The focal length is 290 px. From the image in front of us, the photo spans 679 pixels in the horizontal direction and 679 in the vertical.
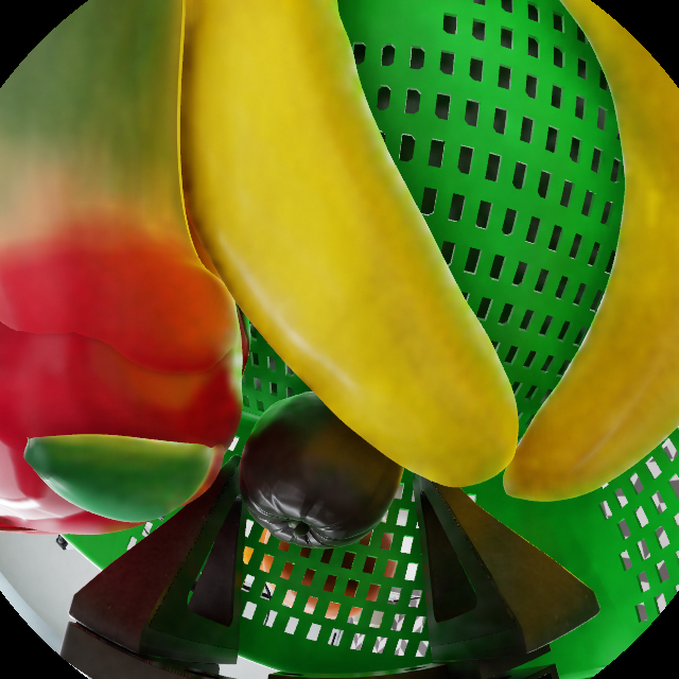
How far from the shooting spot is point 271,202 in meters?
0.032

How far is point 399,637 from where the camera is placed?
0.199ft

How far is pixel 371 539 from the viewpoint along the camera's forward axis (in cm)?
8.7

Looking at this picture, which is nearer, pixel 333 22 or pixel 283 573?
pixel 333 22

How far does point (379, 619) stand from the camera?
12.23 inches

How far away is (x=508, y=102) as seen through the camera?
4.1 centimetres

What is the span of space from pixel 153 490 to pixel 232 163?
0.037m

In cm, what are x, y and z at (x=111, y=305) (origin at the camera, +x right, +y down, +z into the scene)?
(-2.4, -0.4, 2.4)

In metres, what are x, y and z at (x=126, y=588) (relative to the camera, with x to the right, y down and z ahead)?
(-0.042, 0.049, 0.031)

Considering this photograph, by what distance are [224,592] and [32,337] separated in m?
0.093

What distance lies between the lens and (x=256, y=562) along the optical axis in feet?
0.260

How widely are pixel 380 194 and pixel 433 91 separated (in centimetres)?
4.0

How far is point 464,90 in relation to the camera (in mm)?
43

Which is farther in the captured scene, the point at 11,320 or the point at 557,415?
the point at 557,415

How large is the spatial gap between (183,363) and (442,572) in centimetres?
9.5

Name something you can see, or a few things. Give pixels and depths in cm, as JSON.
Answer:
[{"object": "green plastic basket", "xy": [416, 32], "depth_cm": 3.7}]

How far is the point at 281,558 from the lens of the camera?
0.081 meters

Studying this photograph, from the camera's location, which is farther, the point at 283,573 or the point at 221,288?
the point at 283,573
